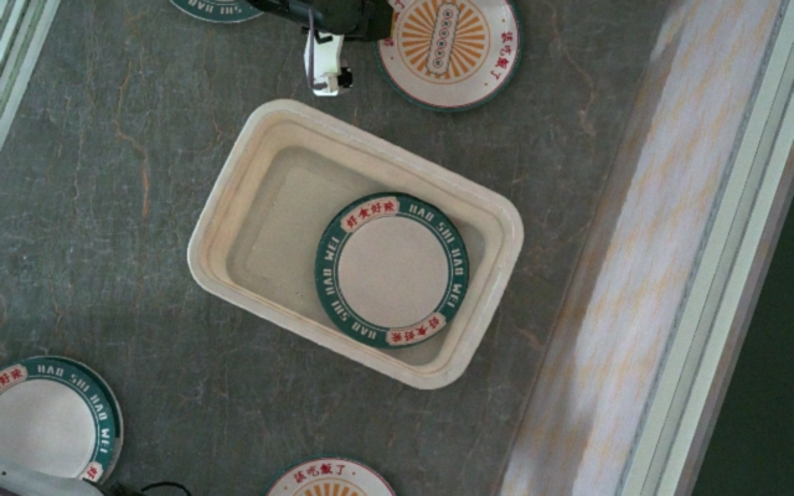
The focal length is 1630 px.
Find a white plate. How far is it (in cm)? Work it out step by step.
Location: (387, 295)
Opposite edges: (356, 204), (424, 340)
Size in the image = sqrt((424 - 356)^2 + (340 - 204)^2) = 152 px
True size ≈ 18.0 cm
Depth = focal length * true size / size in the image = 1630 * 18.0 / 152 = 193.0 cm
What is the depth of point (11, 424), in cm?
192.0
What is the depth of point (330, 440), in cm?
194.6
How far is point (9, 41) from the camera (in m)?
1.981
